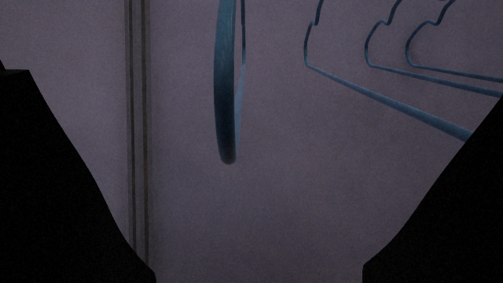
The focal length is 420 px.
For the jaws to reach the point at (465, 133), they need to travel 0.06 m to the right, 0.02 m up and 0.03 m forward.
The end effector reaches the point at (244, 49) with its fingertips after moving 0.01 m to the left, 0.06 m up and 0.38 m forward.
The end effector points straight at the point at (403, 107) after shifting 0.06 m to the right and 0.03 m up.
